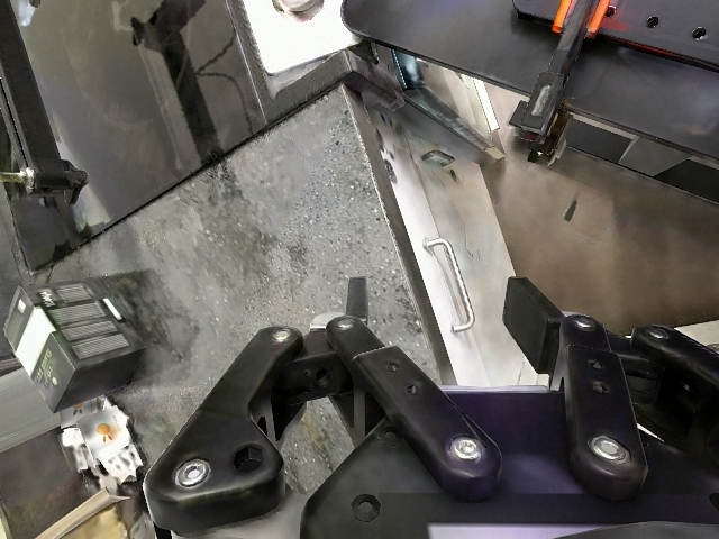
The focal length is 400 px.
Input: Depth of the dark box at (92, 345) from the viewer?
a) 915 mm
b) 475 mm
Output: b
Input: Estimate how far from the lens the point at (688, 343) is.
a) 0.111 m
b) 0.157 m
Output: a
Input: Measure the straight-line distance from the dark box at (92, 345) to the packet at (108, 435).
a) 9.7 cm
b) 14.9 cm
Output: b
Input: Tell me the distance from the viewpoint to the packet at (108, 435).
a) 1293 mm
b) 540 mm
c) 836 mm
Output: b
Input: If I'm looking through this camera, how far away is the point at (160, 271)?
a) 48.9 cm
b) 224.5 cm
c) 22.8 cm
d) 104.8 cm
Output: a
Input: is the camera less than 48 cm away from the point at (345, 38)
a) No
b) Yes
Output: b
